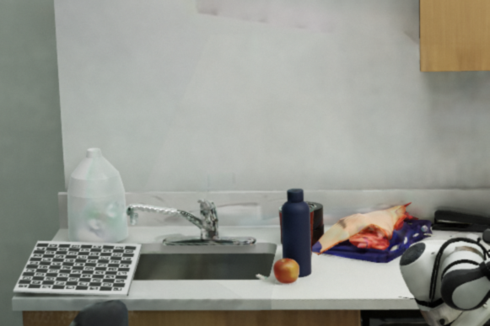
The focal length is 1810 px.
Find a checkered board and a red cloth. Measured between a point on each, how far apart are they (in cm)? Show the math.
Checkered board: pixel (80, 263), depth ≈ 467.9 cm
Red cloth: pixel (362, 238), depth ≈ 466.8 cm
Offset across the image ≈ 73.2 cm
Depth offset = 467.9 - 466.8 = 1.1 cm
Total distance = √(offset across the image² + depth offset²) = √(73.2² + 1.1²) = 73.2 cm
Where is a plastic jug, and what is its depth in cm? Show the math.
Pixel: (94, 190)
Edge pixels: (95, 148), (98, 242)
Apparent size = √((98 - 95)² + (242 - 148)²) = 94 px
Actual size ≈ 25.5 cm
Depth = focal length · actual size / apparent size = 1810 · 25.5 / 94 = 491.0 cm
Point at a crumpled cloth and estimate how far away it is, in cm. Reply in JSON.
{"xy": [338, 234], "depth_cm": 471.3}
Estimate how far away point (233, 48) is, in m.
4.877
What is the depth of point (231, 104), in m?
4.918
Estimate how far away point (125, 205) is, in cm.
491.4
